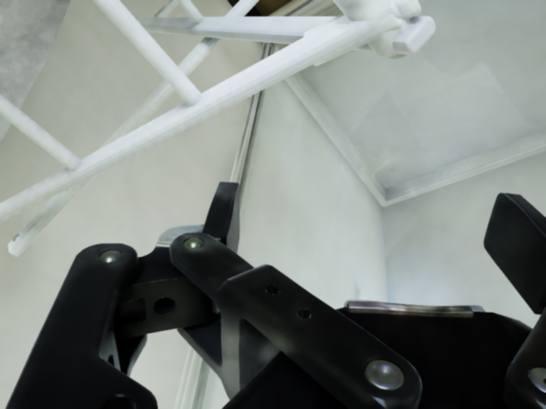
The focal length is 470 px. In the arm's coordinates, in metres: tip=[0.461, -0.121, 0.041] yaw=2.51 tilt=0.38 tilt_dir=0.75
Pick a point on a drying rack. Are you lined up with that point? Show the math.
Drying rack: pixel (316, 43)
Where the gripper would land: (355, 47)
Gap right in the picture ≈ -0.021 m
Gap up in the picture ≈ 0.010 m
Picture right, in the arm's axes = (cos(yaw), sin(yaw)) = (cos(2.51), sin(2.51)) = (-0.807, 0.590)
Picture up, in the arm's axes = (-sin(yaw), cos(yaw)) = (-0.590, -0.807)
Move = gap right × picture right + gap up × picture up = -0.021 × (-0.807, 0.590) + 0.010 × (-0.590, -0.807) = (0.011, -0.020) m
Goal = tip + move = (0.461, -0.121) + (0.011, -0.020) = (0.472, -0.141) m
Length of the move = √(0.011² + (-0.020)²) = 0.023 m
Lined up (within 0.02 m)? 0.023 ≥ 0.02, so no
